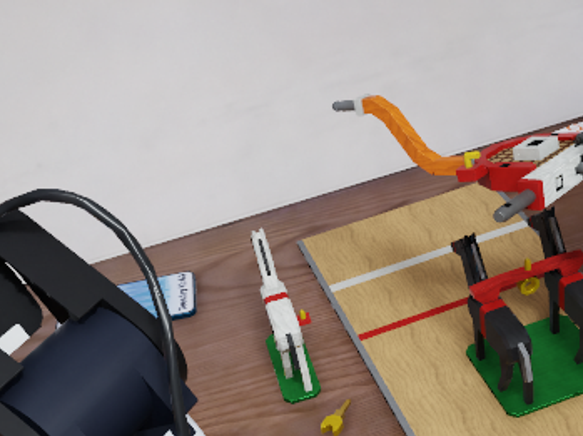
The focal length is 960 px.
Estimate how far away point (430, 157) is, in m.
0.759
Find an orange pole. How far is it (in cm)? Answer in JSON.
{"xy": [428, 159], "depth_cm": 76.0}
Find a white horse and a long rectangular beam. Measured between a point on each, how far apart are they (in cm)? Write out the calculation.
White horse: pixel (286, 324), depth ~ 89.7 cm
Long rectangular beam: pixel (538, 192), depth ~ 63.9 cm
Offset in the image plane ~ 20.9 cm
Depth offset = 89.7 - 63.9 = 25.8 cm
Straight-line distance = sqrt(offset in the image plane**2 + depth offset**2) = sqrt(20.9**2 + 25.8**2) = 33.2 cm
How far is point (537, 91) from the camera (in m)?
1.235
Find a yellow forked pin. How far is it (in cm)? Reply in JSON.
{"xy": [338, 426], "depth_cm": 89.1}
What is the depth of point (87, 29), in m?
1.018
